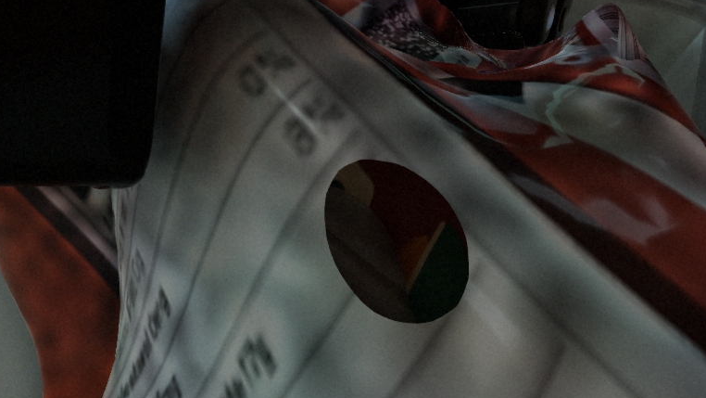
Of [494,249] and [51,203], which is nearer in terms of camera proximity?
[494,249]

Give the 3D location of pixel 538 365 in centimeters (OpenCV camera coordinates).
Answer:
(1.0, 0.9, 1.5)

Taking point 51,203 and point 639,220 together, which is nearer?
point 639,220

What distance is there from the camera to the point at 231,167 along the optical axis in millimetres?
21

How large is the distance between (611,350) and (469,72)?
34 mm

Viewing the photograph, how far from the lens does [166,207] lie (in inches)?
1.00

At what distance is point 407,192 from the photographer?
7.5 centimetres

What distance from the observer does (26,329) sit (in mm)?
61

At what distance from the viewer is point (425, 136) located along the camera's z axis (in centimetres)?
1.8

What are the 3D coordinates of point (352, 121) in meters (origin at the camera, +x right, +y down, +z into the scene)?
(0.000, -0.005, 0.018)

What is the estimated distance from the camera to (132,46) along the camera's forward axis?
0.015 metres

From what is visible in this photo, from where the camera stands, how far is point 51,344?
44 millimetres

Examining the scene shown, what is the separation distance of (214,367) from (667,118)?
4.0cm

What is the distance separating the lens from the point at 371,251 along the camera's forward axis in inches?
2.80

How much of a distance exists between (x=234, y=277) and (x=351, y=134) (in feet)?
0.042

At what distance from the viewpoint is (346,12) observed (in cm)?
6.6

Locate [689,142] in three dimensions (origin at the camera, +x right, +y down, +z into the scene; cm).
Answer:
(2.6, -0.4, 2.2)

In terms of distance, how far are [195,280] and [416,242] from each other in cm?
5.3

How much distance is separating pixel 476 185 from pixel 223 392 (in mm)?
22

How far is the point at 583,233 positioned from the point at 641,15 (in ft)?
1.491
